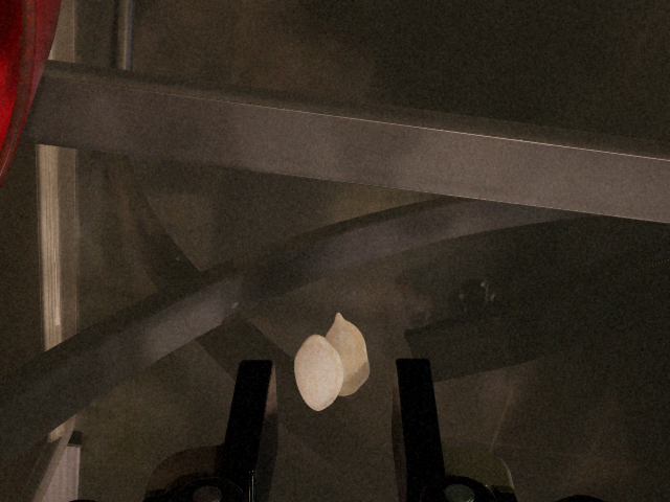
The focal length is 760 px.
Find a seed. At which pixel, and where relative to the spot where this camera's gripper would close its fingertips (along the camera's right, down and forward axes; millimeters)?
(348, 343), offset (3, -12, 4)

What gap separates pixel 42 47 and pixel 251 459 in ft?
0.24

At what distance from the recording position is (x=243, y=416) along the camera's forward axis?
0.14 metres

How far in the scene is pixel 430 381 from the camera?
0.503 feet

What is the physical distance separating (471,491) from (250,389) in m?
0.05

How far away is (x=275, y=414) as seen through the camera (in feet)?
0.54

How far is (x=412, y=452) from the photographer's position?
13.4cm

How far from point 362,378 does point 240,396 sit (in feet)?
0.12

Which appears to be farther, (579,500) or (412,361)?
(412,361)

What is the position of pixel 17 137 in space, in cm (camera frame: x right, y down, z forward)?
(-4.2, -1.5, 10.2)

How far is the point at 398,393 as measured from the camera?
0.503 feet

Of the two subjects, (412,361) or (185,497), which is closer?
(185,497)

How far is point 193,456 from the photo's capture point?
5.44 inches

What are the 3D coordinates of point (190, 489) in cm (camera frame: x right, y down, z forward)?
(-2.4, 3.9, 12.4)

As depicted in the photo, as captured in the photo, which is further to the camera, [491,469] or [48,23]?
[491,469]

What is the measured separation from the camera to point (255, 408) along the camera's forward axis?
5.72 inches

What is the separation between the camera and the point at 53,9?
0.394ft
